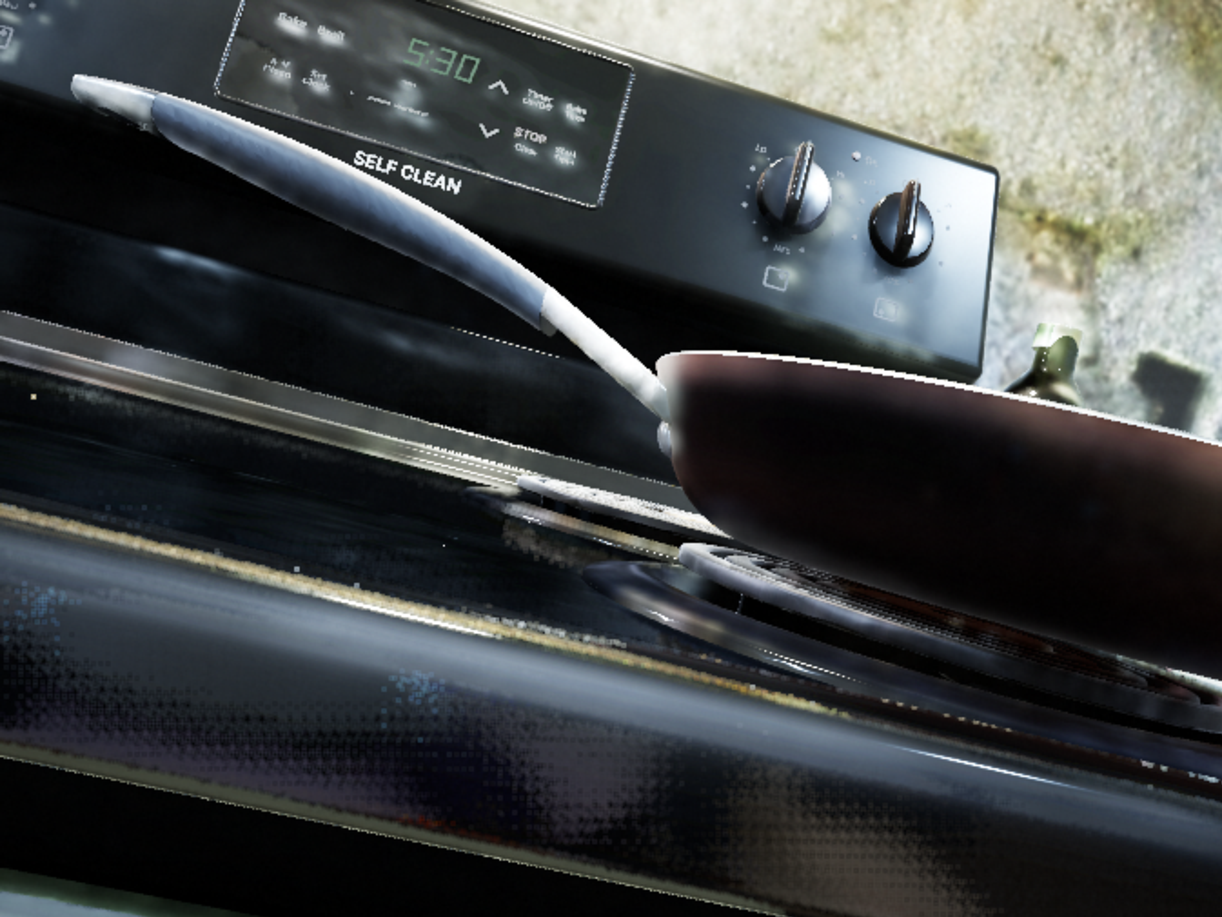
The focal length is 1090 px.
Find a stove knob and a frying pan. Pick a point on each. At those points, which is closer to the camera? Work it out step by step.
Stove knob: pixel (794, 186), depth: about 66.0 cm
Frying pan: pixel (1170, 514), depth: about 18.0 cm
Comparison: 18.0 < 66.0
Closer to the camera: frying pan
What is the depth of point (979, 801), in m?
0.128
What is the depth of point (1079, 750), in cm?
14.2
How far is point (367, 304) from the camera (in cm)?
69.4
